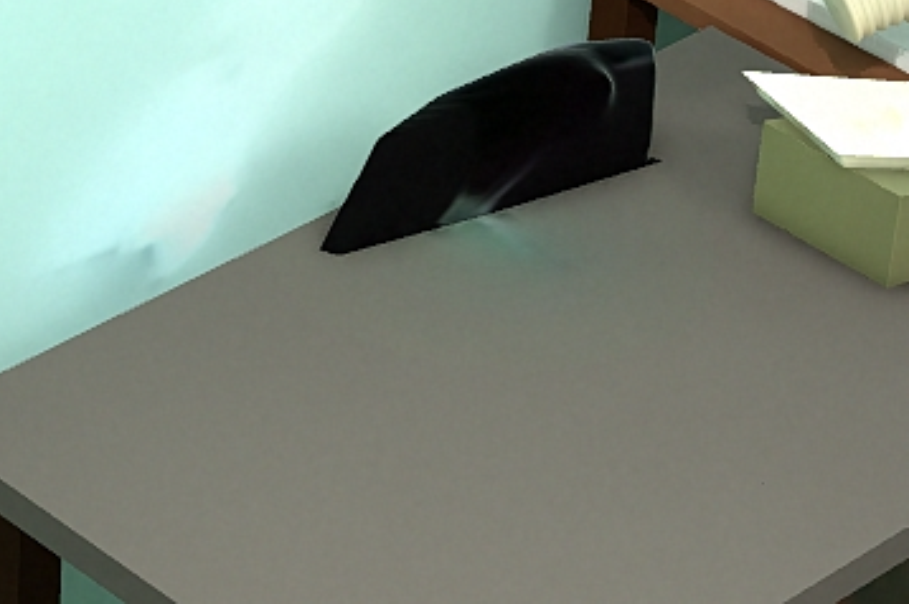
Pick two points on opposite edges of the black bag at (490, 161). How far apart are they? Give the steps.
Physical size ≈ 9.9 cm
Edges: (467, 84), (505, 208)
Size in the image = √((505 − 467)² + (208 − 84)²) = 130 px
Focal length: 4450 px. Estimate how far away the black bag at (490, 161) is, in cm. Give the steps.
Depth = focal length × physical size / size in the image = 4450 × 9.9 / 130 = 338.9 cm
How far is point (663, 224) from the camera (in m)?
3.317
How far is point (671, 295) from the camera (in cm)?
323.8
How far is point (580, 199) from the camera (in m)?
3.340
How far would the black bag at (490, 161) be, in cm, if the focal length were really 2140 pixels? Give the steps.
Depth = focal length × physical size / size in the image = 2140 × 9.9 / 130 = 163.0 cm
